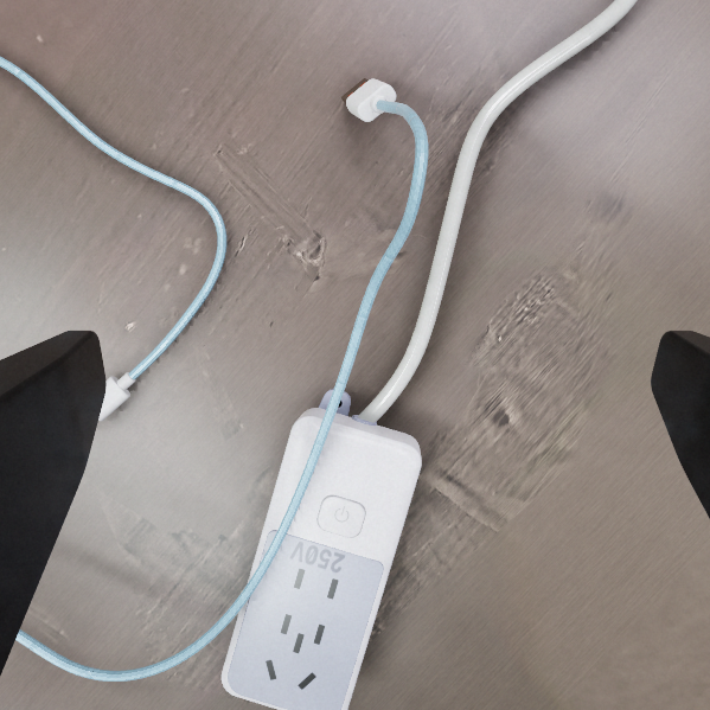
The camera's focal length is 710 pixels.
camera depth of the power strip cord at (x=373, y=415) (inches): 10.8
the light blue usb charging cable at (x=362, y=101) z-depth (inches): 9.8
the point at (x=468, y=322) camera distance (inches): 11.1
